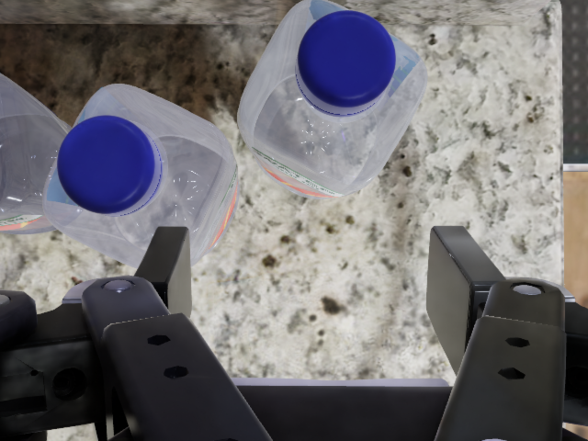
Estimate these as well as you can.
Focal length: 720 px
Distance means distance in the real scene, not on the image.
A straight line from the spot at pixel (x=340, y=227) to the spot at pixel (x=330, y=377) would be 83 mm long.
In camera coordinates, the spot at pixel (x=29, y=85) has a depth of 395 mm.
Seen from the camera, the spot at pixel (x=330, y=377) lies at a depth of 395 mm.
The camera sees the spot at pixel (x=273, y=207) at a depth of 397 mm.
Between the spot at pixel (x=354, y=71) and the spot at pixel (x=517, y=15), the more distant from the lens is the spot at pixel (x=517, y=15).
